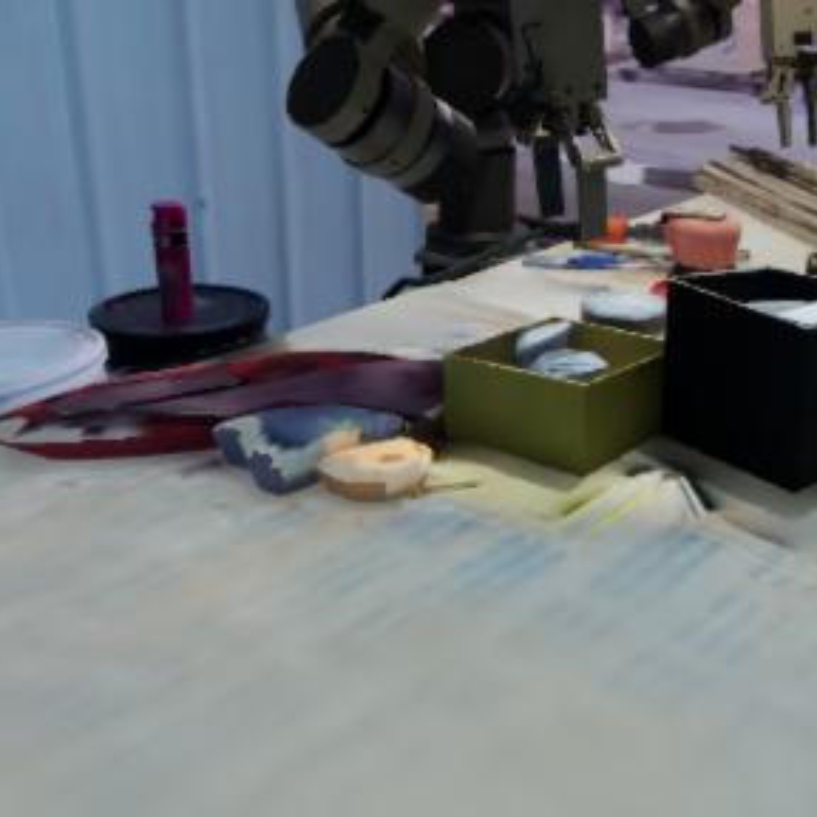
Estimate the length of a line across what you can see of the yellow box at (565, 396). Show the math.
Actual span ≈ 16.8 cm
Opposite edges: (443, 370), (660, 416)
Span in the image = √((660 - 443)² + (416 - 370)²) = 222 px
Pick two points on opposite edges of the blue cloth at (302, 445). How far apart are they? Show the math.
Actual span ≈ 13.0 cm
Opposite edges: (230, 464), (408, 419)
Span in the image = √((408 - 230)² + (464 - 419)²) = 184 px
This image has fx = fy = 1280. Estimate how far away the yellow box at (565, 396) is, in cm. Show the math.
Distance from the camera = focal length · actual span / span in the image = 1280 · 16.8 / 222 = 96.9 cm
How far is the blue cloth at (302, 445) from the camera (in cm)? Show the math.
Distance from the camera = focal length · actual span / span in the image = 1280 · 13.0 / 184 = 90.4 cm
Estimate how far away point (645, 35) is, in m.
1.834
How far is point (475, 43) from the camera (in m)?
1.503
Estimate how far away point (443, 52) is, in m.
1.512
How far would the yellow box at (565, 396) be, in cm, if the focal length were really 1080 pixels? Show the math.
Distance from the camera = focal length · actual span / span in the image = 1080 · 16.8 / 222 = 81.7 cm
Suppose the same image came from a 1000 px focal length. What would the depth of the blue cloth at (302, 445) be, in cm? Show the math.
Distance from the camera = focal length · actual span / span in the image = 1000 · 13.0 / 184 = 70.7 cm
